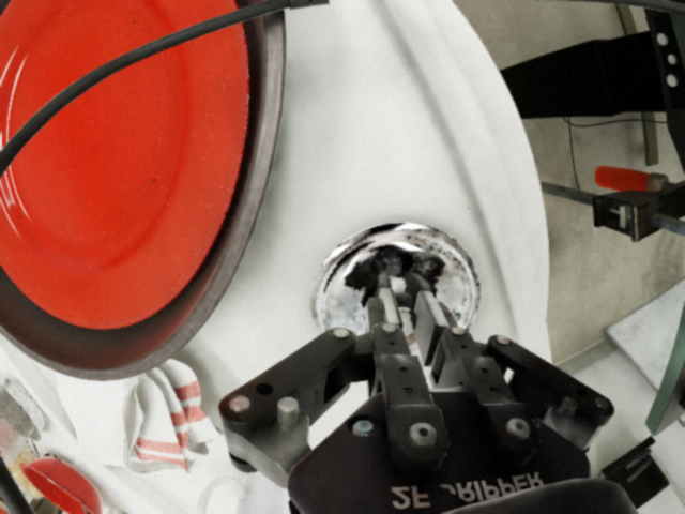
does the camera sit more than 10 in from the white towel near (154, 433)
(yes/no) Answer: No.
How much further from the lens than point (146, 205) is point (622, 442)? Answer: Roughly 19.5 in.
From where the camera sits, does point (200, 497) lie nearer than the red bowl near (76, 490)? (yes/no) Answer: Yes.
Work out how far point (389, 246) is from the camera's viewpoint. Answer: Its depth is about 6.2 in.
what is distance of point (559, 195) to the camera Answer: I'd say 9.0 in.
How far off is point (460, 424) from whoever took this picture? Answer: 3.1 in from the camera.
